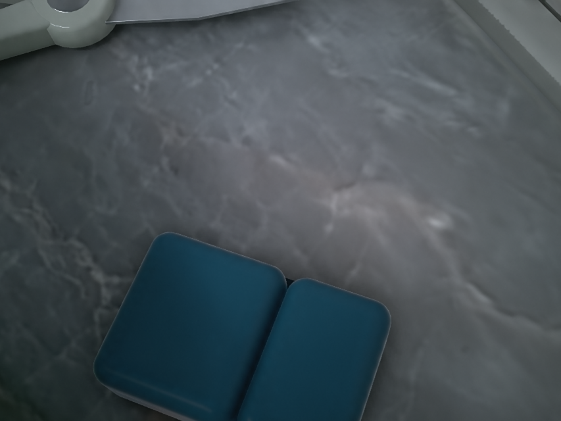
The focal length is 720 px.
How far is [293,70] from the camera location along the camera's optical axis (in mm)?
227

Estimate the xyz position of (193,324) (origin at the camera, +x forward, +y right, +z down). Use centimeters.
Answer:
(16.9, -2.0, 2.7)

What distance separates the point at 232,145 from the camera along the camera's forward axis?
217mm

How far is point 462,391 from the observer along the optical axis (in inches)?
7.20

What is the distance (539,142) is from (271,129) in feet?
0.265

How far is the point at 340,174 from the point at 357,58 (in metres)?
0.042

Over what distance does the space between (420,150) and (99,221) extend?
9.7 centimetres

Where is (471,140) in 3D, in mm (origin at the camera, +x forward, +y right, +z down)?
(214, 58, -21)

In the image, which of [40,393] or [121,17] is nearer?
[40,393]

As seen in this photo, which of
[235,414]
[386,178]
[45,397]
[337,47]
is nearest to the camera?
[235,414]

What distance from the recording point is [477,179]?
0.684 ft

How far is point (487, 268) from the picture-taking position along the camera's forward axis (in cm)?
19.7

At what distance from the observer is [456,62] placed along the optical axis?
227 millimetres

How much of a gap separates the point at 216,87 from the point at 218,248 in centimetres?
6.8

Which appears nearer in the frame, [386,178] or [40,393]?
[40,393]

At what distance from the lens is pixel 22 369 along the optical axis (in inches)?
7.50

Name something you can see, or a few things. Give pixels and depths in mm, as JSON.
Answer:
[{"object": "dark blue small case", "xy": [215, 312], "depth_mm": 170}]

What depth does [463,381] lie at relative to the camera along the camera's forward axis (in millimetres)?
184
